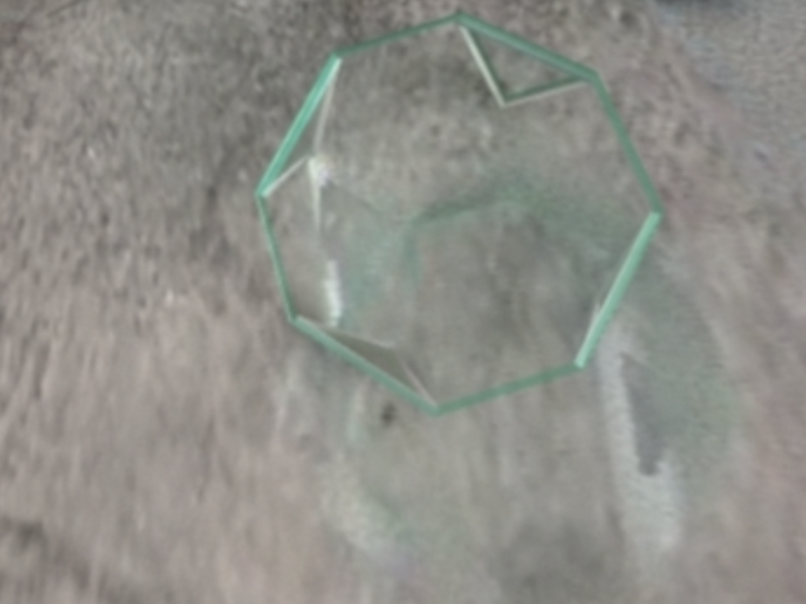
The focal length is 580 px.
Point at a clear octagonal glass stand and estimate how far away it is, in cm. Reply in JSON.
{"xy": [436, 151], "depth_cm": 23.8}
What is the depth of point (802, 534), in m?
0.219
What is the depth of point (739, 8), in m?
0.268
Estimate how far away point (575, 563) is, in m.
0.229
